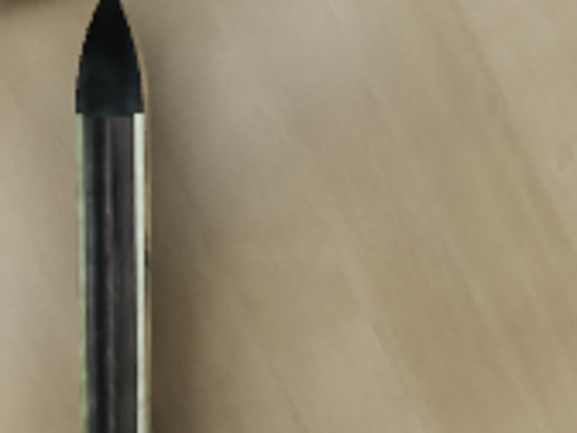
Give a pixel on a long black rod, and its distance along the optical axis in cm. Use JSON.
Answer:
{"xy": [111, 32], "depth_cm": 21.0}

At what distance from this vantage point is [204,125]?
0.257m

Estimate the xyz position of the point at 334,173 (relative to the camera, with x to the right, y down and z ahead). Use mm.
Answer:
(11, -11, 262)

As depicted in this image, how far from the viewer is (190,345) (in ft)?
0.865

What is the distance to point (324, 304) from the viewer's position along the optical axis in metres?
0.266

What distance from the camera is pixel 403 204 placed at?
26.5 cm

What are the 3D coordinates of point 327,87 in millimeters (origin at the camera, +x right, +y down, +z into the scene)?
(9, -32, 259)

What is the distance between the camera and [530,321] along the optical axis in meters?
0.273

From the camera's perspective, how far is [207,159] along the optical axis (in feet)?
0.846

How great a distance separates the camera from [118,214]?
0.216 metres

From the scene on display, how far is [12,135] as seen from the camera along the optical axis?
252mm
